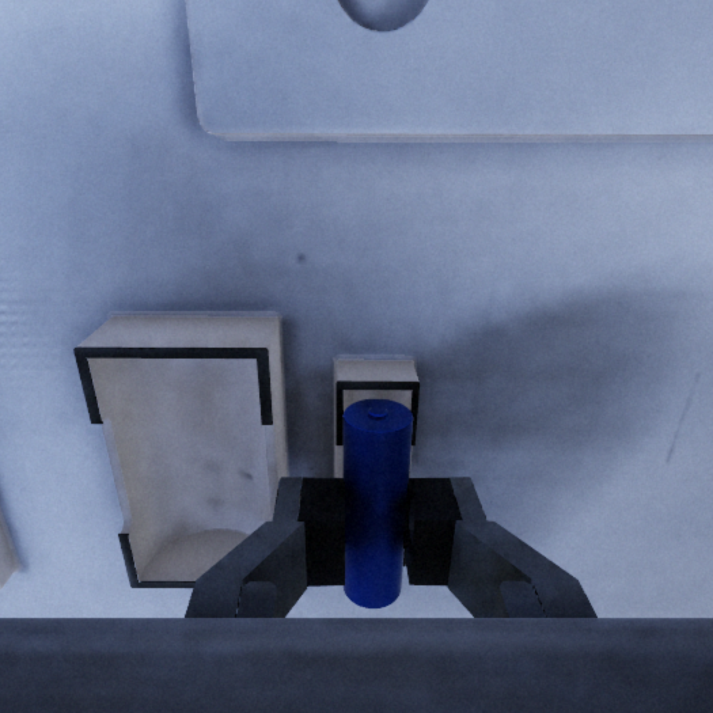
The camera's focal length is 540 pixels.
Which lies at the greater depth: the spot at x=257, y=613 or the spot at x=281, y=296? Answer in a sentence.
Ranking the spot at x=257, y=613 and the spot at x=281, y=296 by depth, the farther comes out as the spot at x=281, y=296.
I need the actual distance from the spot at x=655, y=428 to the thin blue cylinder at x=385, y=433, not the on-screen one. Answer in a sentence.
The actual distance between the spot at x=655, y=428 and the thin blue cylinder at x=385, y=433 is close to 80 mm.
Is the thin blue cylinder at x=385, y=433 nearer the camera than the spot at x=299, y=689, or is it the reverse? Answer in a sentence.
Comparing how far the thin blue cylinder at x=385, y=433 and the spot at x=299, y=689 are from the camera, the nearer is the spot at x=299, y=689.
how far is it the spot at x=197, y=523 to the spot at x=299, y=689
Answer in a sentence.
Between the spot at x=197, y=523 and the spot at x=299, y=689, the distance is 94 mm.
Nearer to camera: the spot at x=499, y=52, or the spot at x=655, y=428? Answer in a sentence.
In the depth comparison of the spot at x=499, y=52 and the spot at x=655, y=428, the closer one is the spot at x=499, y=52.
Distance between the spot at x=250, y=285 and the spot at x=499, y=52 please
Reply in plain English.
Straight-line distance, the spot at x=250, y=285 to the spot at x=499, y=52: 65 mm.
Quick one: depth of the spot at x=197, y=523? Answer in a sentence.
Relative to the camera, the spot at x=197, y=523 sits at a depth of 147 mm.
